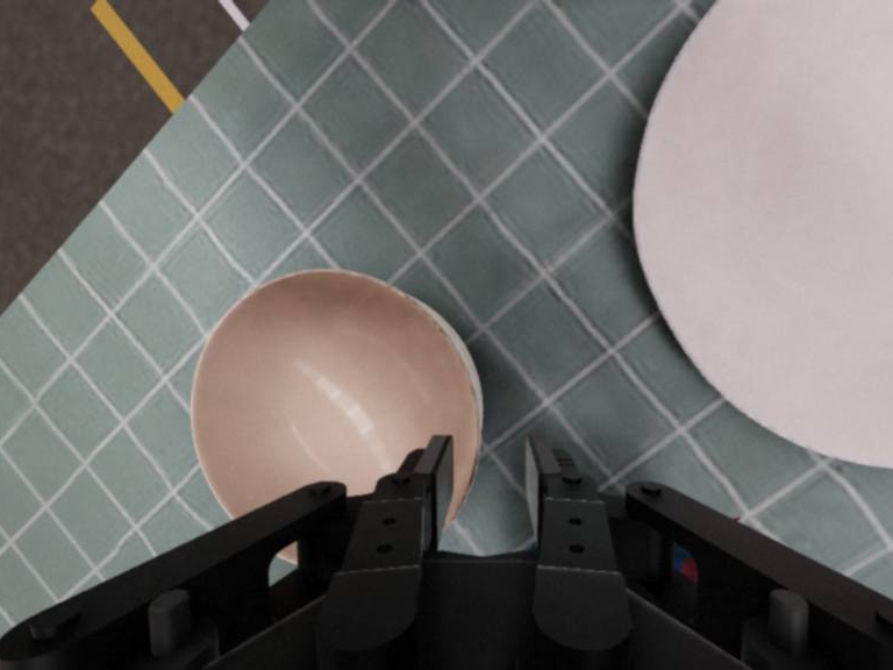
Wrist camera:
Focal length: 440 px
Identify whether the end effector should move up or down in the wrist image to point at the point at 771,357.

Up

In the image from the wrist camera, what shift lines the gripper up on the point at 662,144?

Right by 6.6 cm and up by 11.7 cm

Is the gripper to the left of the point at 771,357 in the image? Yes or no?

Yes

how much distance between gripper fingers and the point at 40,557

About 30.9 cm

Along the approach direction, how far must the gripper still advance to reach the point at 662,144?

About 2.6 cm

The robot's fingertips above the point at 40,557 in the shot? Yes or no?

Yes

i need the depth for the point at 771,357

About 17.5 cm

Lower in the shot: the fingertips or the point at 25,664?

The point at 25,664

